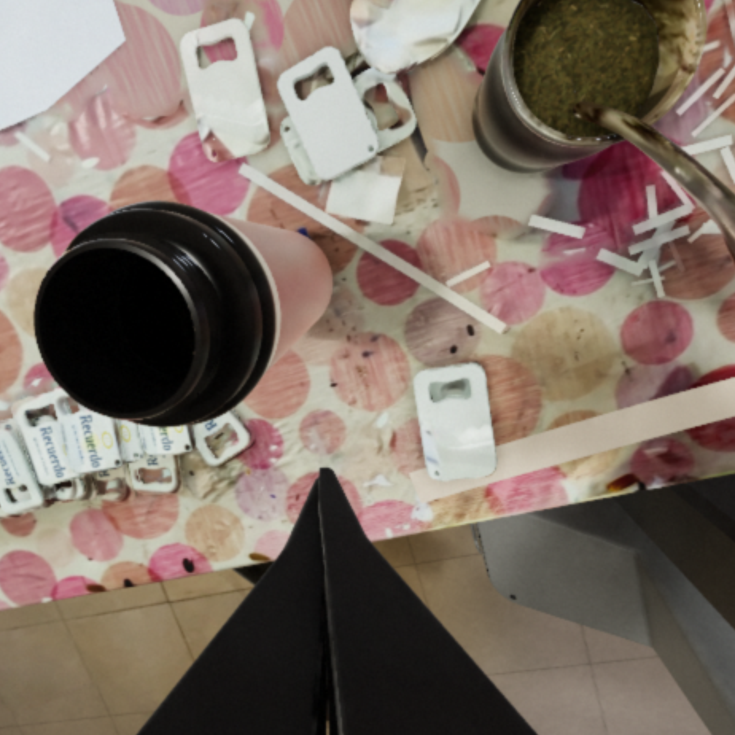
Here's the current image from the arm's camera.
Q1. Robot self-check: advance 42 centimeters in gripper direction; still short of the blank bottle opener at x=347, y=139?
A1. No

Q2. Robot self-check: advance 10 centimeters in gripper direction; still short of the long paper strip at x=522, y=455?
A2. Yes

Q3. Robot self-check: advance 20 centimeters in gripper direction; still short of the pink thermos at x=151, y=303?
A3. No

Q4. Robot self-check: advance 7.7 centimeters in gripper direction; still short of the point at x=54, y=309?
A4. No

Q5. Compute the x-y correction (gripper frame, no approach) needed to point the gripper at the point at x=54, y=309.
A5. 7.9 centimeters left / 3.6 centimeters up

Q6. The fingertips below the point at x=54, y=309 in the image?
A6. Yes

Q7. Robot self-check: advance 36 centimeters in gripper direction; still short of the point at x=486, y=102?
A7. No

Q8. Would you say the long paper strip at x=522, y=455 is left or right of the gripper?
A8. right

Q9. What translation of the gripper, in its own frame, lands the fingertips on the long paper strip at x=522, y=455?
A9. 14.7 centimeters right / 13.3 centimeters down / 16.7 centimeters forward

